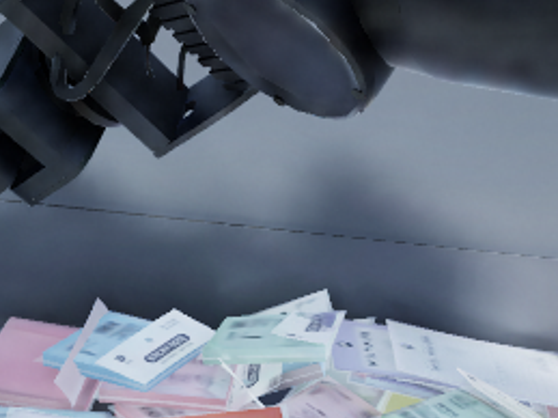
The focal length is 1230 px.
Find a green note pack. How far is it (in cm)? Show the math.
Position in the image: (238, 335)
Endpoints: (209, 340), (335, 334)
Apparent span = √((335 − 209)² + (340 − 334)²) = 126 px
Physical span ≈ 7.9 cm
Depth = focal length × physical span ÷ apparent span = 1230 × 7.9 ÷ 126 = 77.1 cm
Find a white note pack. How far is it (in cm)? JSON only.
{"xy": [548, 382], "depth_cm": 79.1}
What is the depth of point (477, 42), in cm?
35.7
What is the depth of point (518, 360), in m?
0.817
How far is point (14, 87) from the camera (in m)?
0.529
